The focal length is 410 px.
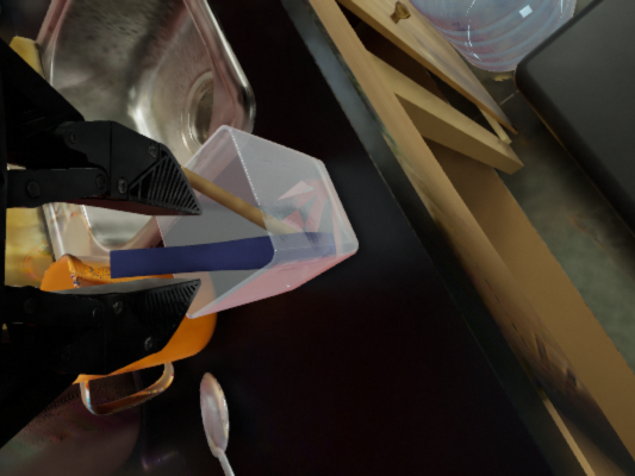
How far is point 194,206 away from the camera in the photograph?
192mm

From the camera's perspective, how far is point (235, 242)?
0.766 ft

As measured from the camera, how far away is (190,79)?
559 millimetres

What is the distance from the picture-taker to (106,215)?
1.631 ft

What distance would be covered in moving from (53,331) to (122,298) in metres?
0.021

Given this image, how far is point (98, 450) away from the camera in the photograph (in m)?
0.359

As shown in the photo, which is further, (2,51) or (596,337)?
(596,337)

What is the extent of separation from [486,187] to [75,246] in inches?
31.35

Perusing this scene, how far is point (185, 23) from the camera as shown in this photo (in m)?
0.554

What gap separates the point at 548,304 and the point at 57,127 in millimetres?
926

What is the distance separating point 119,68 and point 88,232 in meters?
0.272

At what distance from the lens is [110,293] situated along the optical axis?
13.2cm

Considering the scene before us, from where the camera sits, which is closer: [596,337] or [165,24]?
[165,24]

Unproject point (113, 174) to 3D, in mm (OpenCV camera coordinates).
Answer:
(-64, -20, 128)

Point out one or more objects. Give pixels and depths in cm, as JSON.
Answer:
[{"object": "metal spoon", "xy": [215, 393], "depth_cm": 31.5}, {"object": "dark blue utensil", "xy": [257, 257], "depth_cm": 23.4}]

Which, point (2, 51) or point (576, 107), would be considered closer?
point (2, 51)

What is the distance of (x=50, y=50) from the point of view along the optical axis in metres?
0.533

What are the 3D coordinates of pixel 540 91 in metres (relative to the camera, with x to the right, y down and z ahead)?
(0.428, -0.283, 0.802)
